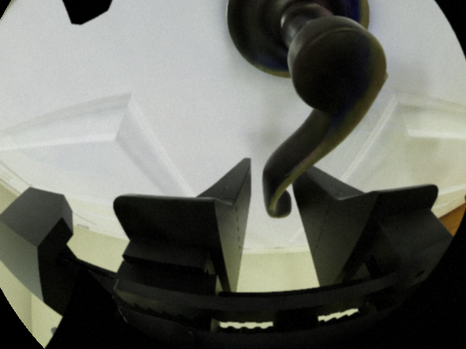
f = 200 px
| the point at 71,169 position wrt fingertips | Left by 27.0 centimetres, down by 4.9 centimetres, forward by 6.8 centimetres. |
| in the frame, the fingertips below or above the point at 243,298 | Above. |
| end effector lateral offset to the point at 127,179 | Left by 16.6 centimetres. |
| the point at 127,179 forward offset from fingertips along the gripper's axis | 7.6 centimetres. |
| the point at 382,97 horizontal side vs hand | Right. |
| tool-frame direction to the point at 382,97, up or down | Up. |
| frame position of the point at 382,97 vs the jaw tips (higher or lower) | Higher. |
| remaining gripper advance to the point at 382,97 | 1.2 centimetres. |
